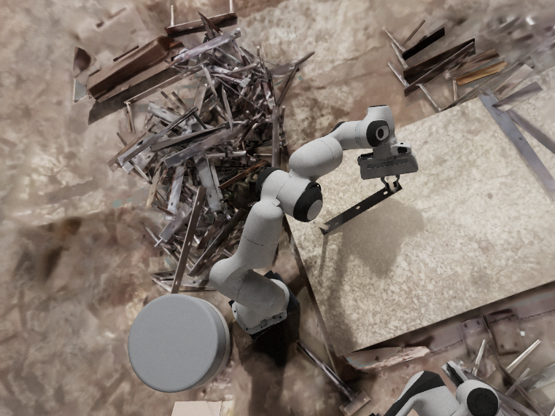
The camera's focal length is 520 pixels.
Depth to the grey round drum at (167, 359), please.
1.88m

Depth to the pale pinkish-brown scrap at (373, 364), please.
1.86m

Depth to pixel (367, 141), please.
1.71m

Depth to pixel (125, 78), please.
2.34m

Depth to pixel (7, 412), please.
2.13m

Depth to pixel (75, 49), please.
2.42m

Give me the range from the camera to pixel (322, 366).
1.88m

